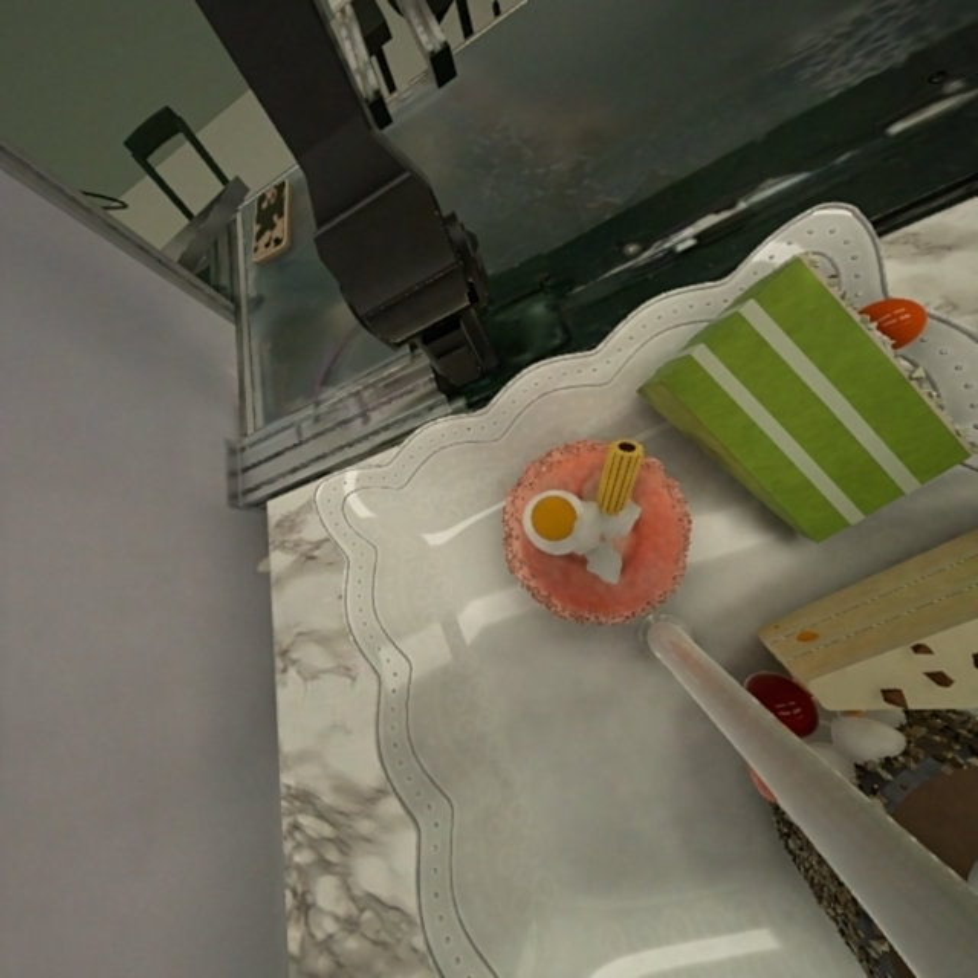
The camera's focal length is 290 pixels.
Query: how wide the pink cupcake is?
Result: For the pink cupcake, the width is 4.9 centimeters.
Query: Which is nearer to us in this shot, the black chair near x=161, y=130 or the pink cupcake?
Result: Of the pink cupcake and the black chair near x=161, y=130, the one nearer the lens is the pink cupcake.
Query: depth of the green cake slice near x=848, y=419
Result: The image puts the green cake slice near x=848, y=419 at a depth of 7.0 centimeters.
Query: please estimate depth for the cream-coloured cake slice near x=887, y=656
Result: The cream-coloured cake slice near x=887, y=656 lies at roughly 5.5 centimeters from the camera.
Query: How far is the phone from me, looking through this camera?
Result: As far as I can tell, the phone is 43.1 centimeters from the camera.
